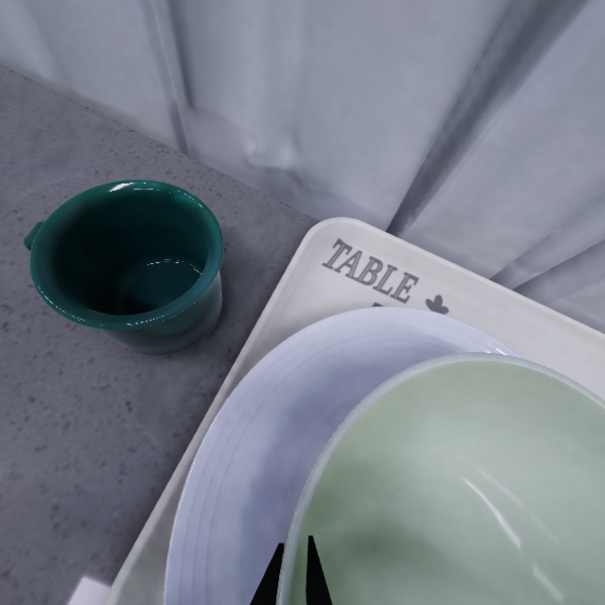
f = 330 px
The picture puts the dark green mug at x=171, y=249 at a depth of 21.8 centimetres.
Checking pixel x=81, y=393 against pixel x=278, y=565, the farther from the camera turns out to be pixel x=81, y=393.
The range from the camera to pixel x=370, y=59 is 17.4 centimetres.
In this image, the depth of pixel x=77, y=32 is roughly 23.3 centimetres.
